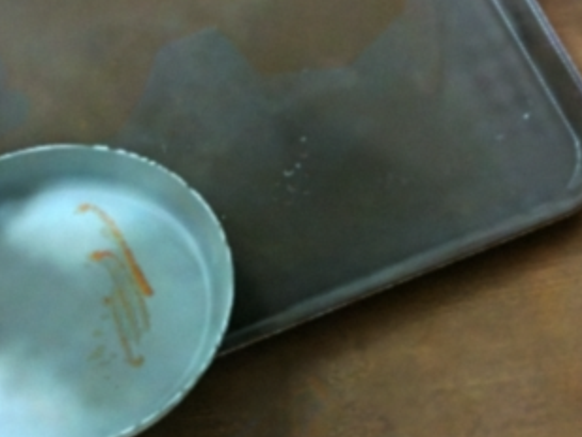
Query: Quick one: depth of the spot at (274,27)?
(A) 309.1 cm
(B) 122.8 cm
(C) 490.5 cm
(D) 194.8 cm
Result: (B)
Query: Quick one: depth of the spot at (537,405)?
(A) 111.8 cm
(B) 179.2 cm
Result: (A)
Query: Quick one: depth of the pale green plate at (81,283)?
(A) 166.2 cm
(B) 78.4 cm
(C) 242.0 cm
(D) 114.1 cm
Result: (D)
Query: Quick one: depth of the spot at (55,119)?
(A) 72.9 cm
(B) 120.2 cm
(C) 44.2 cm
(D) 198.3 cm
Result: (B)
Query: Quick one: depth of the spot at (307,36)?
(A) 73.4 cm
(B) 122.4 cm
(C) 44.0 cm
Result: (B)
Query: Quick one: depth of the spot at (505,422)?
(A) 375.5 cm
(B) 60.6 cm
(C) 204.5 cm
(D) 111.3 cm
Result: (D)
